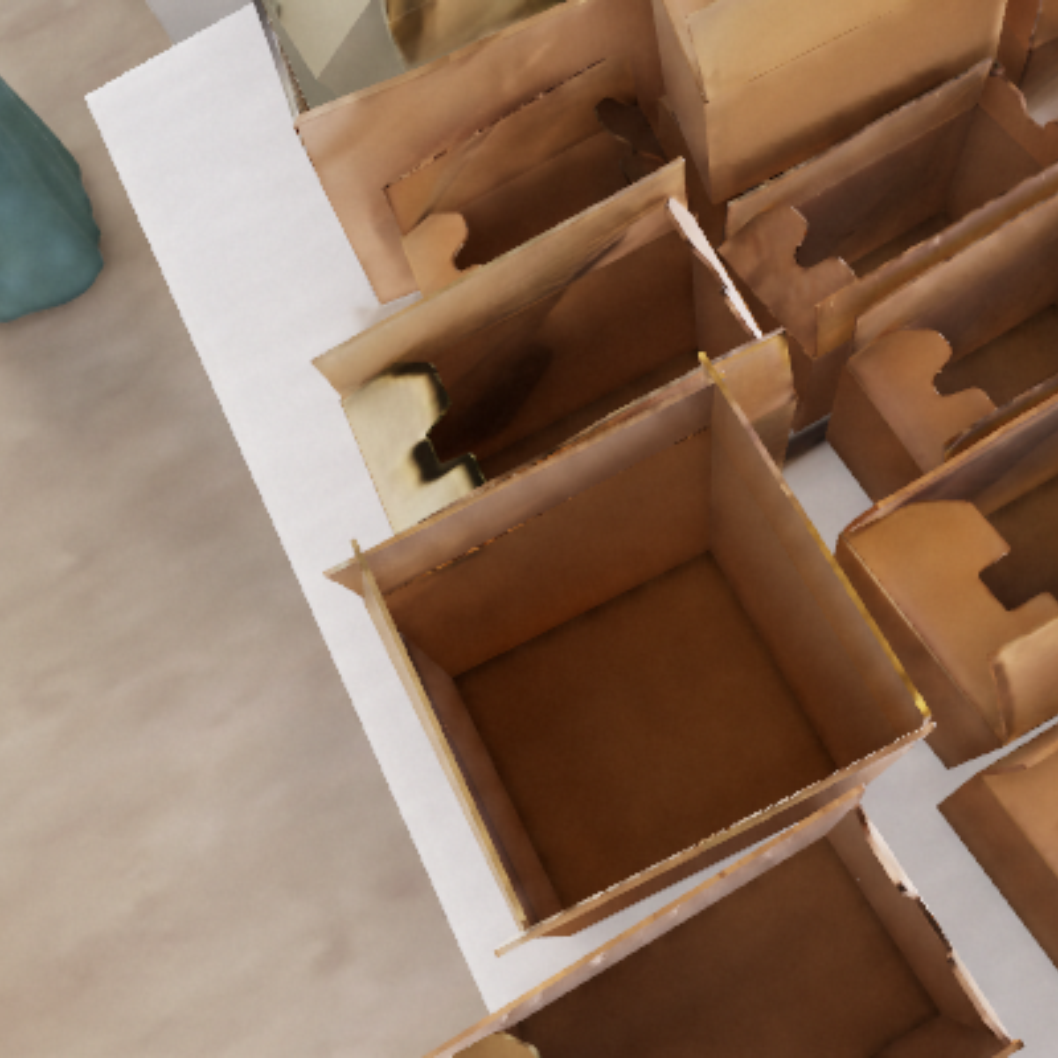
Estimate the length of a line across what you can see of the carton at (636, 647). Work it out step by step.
Physical size: about 18.5 cm
Endpoints: (436, 755), (827, 545)
Size in pixels = sqrt((827 - 436)^2 + (755 - 545)^2) = 444 px
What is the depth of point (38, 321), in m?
1.730
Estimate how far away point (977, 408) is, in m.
0.658
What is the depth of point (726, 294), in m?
0.613
